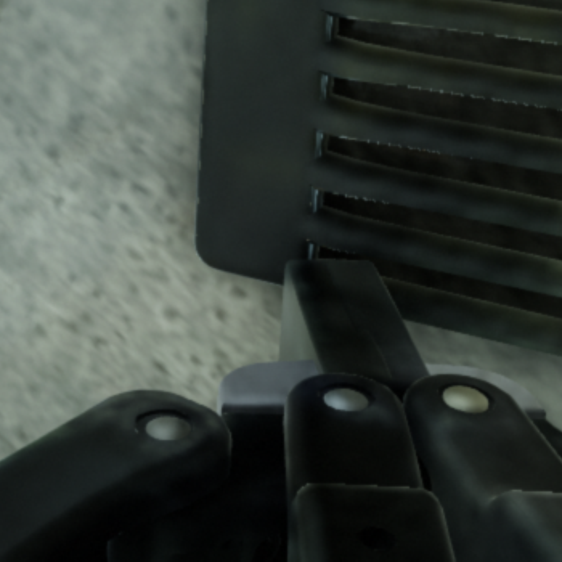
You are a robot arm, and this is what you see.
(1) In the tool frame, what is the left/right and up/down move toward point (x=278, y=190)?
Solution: left 0.5 centimeters / up 1.6 centimeters
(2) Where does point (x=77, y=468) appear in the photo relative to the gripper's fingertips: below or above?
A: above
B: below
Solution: B
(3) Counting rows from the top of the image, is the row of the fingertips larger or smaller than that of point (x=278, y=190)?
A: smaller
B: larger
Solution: B
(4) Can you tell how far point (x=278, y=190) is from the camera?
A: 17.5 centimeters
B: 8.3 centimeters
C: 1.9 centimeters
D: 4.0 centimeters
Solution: A
